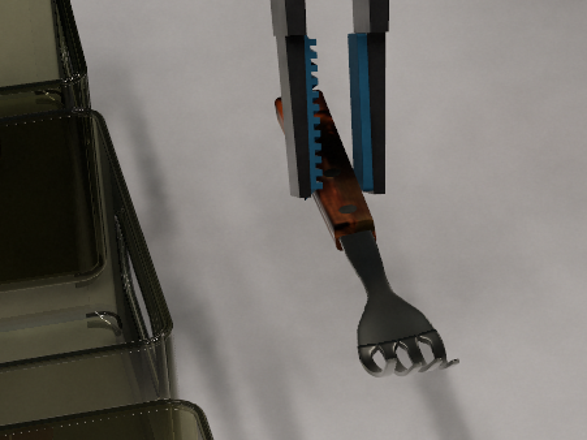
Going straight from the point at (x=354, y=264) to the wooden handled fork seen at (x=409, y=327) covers 1.5 in.
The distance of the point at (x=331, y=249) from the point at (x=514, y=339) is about 3.5 in.
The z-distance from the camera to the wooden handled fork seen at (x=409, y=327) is 34.2 in.
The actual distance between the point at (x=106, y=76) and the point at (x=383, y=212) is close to 6.3 in.
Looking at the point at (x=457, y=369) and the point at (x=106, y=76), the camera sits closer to the point at (x=457, y=369).
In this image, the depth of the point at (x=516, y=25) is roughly 46.8 in.
